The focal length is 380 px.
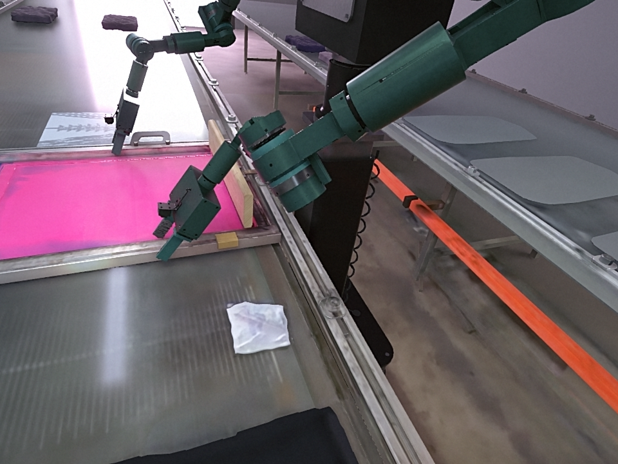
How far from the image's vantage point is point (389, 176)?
73.91 inches

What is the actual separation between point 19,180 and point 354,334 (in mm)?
971

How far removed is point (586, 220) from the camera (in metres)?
1.211

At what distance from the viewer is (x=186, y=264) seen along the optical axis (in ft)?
2.696

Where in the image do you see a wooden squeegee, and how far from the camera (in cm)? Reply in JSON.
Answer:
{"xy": [235, 183], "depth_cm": 92.2}

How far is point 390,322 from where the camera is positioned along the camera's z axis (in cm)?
178.7

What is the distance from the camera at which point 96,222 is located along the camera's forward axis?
35.20 inches

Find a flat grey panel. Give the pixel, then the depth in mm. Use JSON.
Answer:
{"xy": [459, 131], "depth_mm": 1772}

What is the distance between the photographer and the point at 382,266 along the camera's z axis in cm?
212.0

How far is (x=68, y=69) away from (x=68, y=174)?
3.794 feet

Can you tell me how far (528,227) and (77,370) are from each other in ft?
3.800

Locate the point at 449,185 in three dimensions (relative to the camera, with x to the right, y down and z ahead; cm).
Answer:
(64.2, -21.1, 173.1)

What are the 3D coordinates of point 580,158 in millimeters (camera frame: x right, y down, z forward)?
(1196, -322, 1665)

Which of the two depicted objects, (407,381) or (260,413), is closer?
(260,413)

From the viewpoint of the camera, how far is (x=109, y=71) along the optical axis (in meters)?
1.911

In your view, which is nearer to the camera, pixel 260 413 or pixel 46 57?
pixel 260 413

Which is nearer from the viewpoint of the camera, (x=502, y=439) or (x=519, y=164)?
(x=502, y=439)

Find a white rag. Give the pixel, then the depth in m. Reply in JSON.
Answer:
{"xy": [260, 325], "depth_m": 0.704}

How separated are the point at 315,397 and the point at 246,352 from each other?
0.141m

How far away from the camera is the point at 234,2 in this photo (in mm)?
1097
